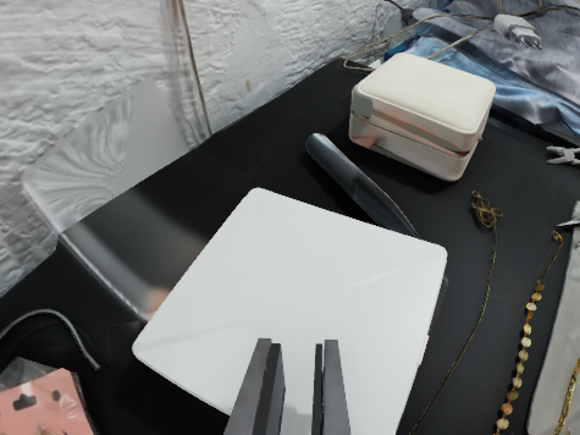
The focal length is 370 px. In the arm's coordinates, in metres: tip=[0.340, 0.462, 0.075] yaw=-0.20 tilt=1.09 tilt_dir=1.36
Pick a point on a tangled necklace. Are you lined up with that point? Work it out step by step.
Tangled necklace: pixel (481, 209)
Going straight down, the gripper lands at: (302, 385)
Error right in the picture ~ 0.115 m
Error up in the picture ~ 0.119 m
Picture right, in the arm's axes = (cos(yaw), sin(yaw)) = (cos(-0.20), sin(-0.20)) = (0.980, -0.199)
Picture up, in the arm's axes = (-sin(yaw), cos(yaw)) = (0.199, 0.980)
Move = error right * picture right + error up * picture up = 0.115 * (0.980, -0.199) + 0.119 * (0.199, 0.980) = (0.136, 0.094) m
Goal = tip + move = (0.340, 0.462) + (0.136, 0.094) = (0.476, 0.556) m
Distance to move = sqrt(0.136**2 + 0.094**2) = 0.165 m
Lined up (within 0.02 m)? 0.165 >= 0.02, so no
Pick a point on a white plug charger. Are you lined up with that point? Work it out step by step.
White plug charger: pixel (529, 36)
Going straight down, the gripper lands at: (302, 385)
Error right in the picture ~ 0.241 m
Error up in the picture ~ 0.335 m
Picture right, in the arm's axes = (cos(yaw), sin(yaw)) = (cos(-0.20), sin(-0.20)) = (0.980, -0.199)
Picture up, in the arm's axes = (-sin(yaw), cos(yaw)) = (0.199, 0.980)
Move = error right * picture right + error up * picture up = 0.241 * (0.980, -0.199) + 0.335 * (0.199, 0.980) = (0.303, 0.280) m
Goal = tip + move = (0.340, 0.462) + (0.303, 0.280) = (0.643, 0.742) m
Distance to move = sqrt(0.303**2 + 0.280**2) = 0.413 m
Lined up (within 0.02 m)? 0.413 >= 0.02, so no
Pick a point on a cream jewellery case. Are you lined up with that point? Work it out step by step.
Cream jewellery case: pixel (442, 121)
Going straight down, the gripper lands at: (302, 385)
Error right in the picture ~ 0.086 m
Error up in the picture ~ 0.163 m
Picture right, in the arm's axes = (cos(yaw), sin(yaw)) = (cos(-0.20), sin(-0.20)) = (0.980, -0.199)
Picture up, in the arm's axes = (-sin(yaw), cos(yaw)) = (0.199, 0.980)
Move = error right * picture right + error up * picture up = 0.086 * (0.980, -0.199) + 0.163 * (0.199, 0.980) = (0.117, 0.143) m
Goal = tip + move = (0.340, 0.462) + (0.117, 0.143) = (0.457, 0.605) m
Distance to move = sqrt(0.117**2 + 0.143**2) = 0.185 m
Lined up (within 0.02 m)? 0.185 >= 0.02, so no
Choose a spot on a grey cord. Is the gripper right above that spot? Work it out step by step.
Grey cord: pixel (55, 313)
Going straight down, the gripper lands at: (302, 385)
Error right in the picture ~ -0.150 m
Error up in the picture ~ 0.027 m
Picture right, in the arm's axes = (cos(yaw), sin(yaw)) = (cos(-0.20), sin(-0.20)) = (0.980, -0.199)
Picture up, in the arm's axes = (-sin(yaw), cos(yaw)) = (0.199, 0.980)
Move = error right * picture right + error up * picture up = -0.150 * (0.980, -0.199) + 0.027 * (0.199, 0.980) = (-0.142, 0.056) m
Goal = tip + move = (0.340, 0.462) + (-0.142, 0.056) = (0.198, 0.518) m
Distance to move = sqrt((-0.142)**2 + 0.056**2) = 0.153 m
Lined up (within 0.02 m)? 0.153 >= 0.02, so no
